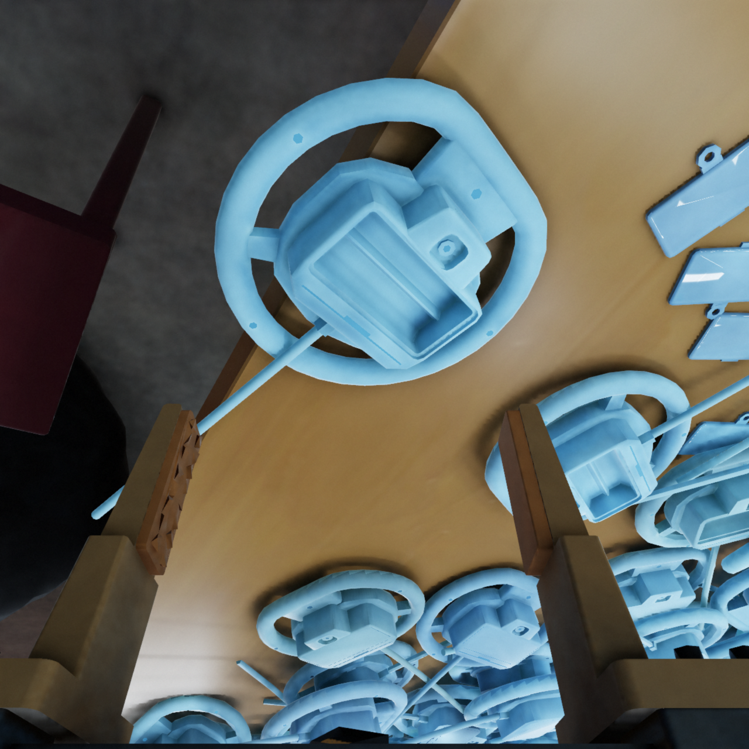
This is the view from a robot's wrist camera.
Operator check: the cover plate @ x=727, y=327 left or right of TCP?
Right.
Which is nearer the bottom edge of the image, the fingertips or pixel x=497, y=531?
Pixel x=497, y=531.
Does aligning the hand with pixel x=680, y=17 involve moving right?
Yes.
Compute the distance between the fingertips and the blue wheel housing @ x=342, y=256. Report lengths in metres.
0.057 metres.
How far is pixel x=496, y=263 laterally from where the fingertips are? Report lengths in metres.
0.049 metres right.
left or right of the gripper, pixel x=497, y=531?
Right.
